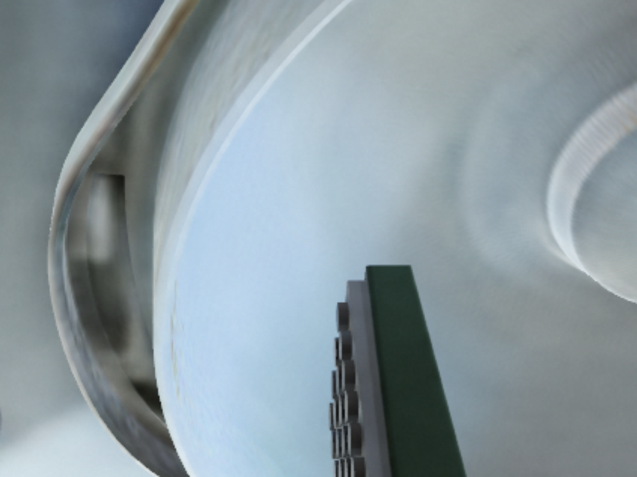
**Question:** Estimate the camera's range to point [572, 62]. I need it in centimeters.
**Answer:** approx. 17.0 centimeters

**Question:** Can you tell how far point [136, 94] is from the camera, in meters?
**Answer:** approx. 0.142 meters

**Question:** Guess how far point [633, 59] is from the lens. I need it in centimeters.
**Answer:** approx. 16.6 centimeters

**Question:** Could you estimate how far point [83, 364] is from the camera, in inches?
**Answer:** approx. 6.7 inches

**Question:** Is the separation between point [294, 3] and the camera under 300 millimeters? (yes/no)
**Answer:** yes

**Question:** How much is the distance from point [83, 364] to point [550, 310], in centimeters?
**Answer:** approx. 6.9 centimeters

